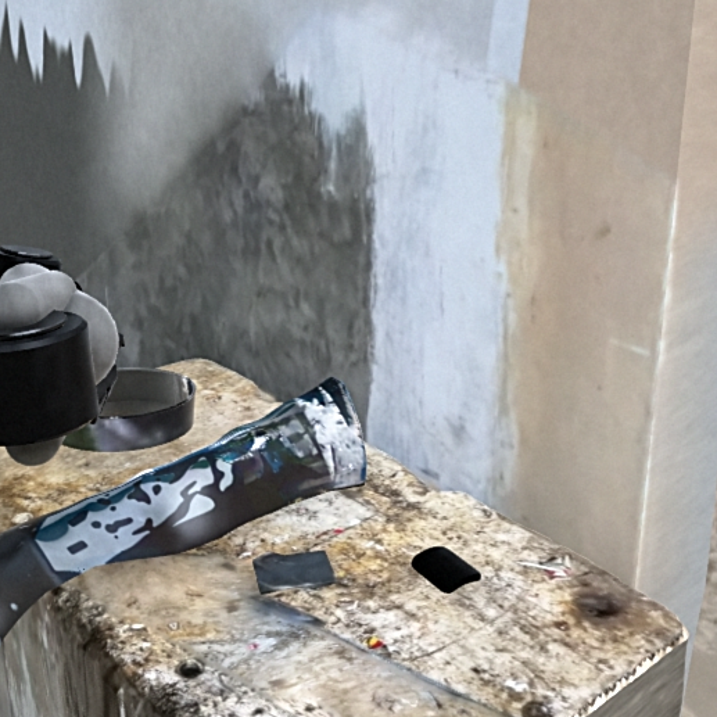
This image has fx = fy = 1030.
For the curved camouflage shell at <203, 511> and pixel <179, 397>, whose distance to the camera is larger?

pixel <179, 397>

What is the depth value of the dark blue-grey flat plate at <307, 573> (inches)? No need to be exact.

38 inches

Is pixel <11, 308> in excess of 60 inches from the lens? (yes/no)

no

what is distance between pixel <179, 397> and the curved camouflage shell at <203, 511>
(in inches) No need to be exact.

10 inches

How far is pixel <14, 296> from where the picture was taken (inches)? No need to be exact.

24 inches

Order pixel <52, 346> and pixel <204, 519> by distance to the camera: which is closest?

pixel <52, 346>

